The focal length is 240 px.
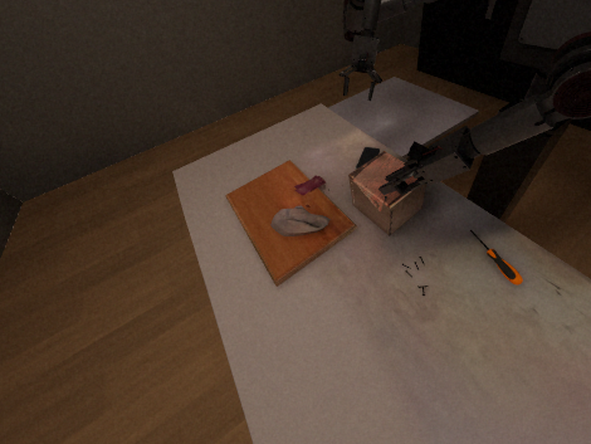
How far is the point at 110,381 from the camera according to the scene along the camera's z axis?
145.0 centimetres

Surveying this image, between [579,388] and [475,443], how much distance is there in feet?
0.743

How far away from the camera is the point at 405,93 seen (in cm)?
128.8

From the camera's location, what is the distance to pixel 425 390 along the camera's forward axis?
0.496m

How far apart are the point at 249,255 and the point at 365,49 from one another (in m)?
0.765

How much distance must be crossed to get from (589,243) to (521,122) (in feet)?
4.899

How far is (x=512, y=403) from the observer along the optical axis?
44.0cm

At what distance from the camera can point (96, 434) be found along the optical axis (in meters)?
1.333

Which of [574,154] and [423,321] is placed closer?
[423,321]

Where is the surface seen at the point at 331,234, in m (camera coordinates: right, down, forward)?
(0.121, 0.031, 0.739)

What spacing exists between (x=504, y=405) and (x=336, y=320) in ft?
1.175

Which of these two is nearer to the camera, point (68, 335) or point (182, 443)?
point (182, 443)

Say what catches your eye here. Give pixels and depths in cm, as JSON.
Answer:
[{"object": "light wooden box", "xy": [411, 206], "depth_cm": 66.7}, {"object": "orange brown wooden board", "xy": [263, 198], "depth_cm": 90.9}, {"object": "grey cloth rag", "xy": [294, 220], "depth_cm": 79.1}]

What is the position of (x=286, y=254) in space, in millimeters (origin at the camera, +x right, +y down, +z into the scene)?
(-12, 87, 746)

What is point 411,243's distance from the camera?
0.670 metres

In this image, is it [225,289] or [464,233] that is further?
[225,289]

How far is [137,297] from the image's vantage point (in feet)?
5.571

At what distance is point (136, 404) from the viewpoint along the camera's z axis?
1.349 m
